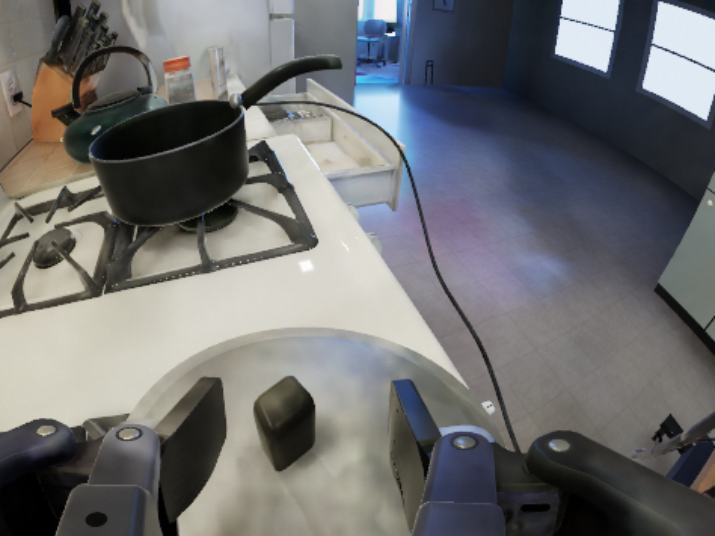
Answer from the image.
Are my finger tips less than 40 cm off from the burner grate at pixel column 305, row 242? Yes
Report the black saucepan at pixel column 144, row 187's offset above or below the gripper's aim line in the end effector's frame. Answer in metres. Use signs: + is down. -0.102
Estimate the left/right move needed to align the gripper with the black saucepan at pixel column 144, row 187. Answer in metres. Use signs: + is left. 0.171
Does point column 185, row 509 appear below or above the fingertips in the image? Below
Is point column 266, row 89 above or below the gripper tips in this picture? Above
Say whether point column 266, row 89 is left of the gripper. Yes
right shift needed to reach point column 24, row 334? No
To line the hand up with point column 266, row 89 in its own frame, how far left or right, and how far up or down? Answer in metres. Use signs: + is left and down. [0.069, -0.235]
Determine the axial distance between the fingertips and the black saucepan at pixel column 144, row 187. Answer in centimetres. 21.1
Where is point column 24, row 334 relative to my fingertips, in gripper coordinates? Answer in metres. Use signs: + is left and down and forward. [0.294, 0.040, 0.156]
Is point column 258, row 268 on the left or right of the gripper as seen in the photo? left
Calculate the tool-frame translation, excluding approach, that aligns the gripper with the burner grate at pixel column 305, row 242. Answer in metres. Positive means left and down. [0.016, -0.049]
